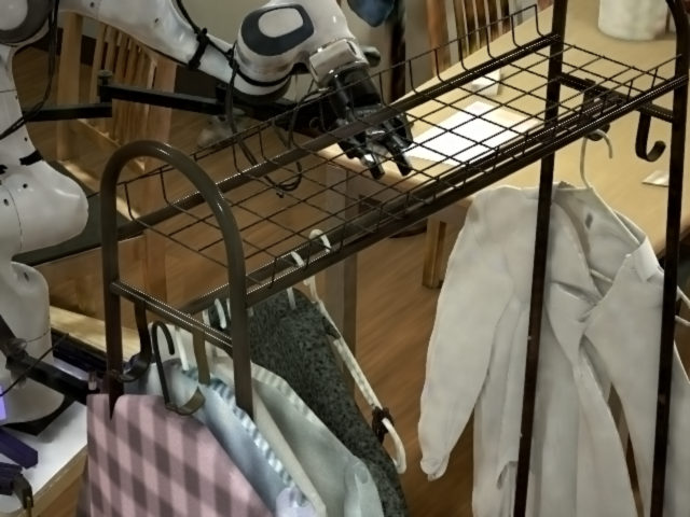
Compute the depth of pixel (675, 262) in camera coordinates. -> about 2.72 meters
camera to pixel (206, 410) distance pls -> about 2.16 meters
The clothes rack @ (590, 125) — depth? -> about 2.45 meters
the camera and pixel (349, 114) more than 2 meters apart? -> yep
